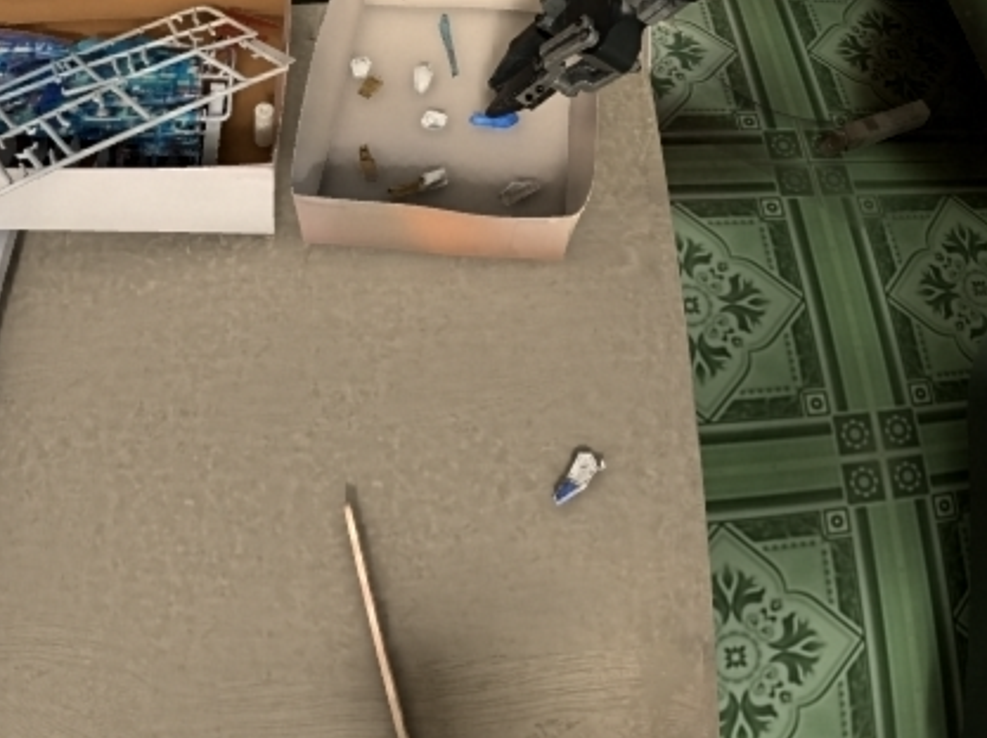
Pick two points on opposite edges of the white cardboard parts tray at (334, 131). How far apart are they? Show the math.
Physical size: about 18.7 cm
Edges: (305, 95), (595, 120)
Size in pixels = sqrt((595 - 305)^2 + (120 - 95)^2) = 291 px
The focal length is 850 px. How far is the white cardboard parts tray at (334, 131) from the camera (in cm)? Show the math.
Distance = focal length * physical size / size in pixels = 850 * 18.7 / 291 = 54.6 cm
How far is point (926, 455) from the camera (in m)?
0.683
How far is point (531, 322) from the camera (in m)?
0.498
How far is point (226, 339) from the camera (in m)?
0.496
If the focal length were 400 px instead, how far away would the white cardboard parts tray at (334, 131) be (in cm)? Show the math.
Distance = focal length * physical size / size in pixels = 400 * 18.7 / 291 = 25.7 cm
